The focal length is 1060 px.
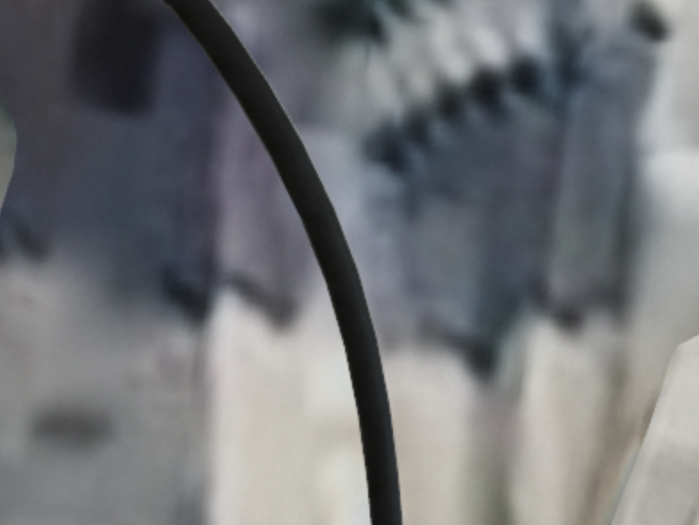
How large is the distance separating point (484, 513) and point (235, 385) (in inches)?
2.44

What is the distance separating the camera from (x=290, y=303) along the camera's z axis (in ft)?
0.742

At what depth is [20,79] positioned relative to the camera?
225mm

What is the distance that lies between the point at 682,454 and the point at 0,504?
142 mm

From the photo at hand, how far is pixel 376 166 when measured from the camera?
228 mm

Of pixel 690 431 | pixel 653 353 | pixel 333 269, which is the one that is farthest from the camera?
pixel 653 353

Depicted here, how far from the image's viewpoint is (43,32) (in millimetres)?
226

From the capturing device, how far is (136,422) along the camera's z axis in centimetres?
22.2

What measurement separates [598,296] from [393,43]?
0.071m

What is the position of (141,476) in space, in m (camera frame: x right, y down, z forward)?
(-0.045, 0.046, 0.224)

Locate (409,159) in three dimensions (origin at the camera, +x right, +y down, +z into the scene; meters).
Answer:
(0.013, -0.022, 0.228)

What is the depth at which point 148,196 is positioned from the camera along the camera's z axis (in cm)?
22.6

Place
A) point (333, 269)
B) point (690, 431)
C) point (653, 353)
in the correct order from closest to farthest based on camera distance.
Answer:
point (333, 269) → point (690, 431) → point (653, 353)

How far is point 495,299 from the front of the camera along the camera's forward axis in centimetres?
23.3

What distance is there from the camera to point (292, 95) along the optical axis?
0.229 meters

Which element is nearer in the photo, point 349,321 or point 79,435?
point 349,321

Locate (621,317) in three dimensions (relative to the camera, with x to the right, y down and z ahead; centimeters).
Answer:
(5.9, 1.2, 23.5)

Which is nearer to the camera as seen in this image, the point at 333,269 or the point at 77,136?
the point at 333,269

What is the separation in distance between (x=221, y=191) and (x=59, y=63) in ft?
0.147

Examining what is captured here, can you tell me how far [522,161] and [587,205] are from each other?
18mm

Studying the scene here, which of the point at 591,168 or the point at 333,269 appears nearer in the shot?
the point at 333,269

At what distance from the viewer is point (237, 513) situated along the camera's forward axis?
0.226m

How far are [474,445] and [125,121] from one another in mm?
104
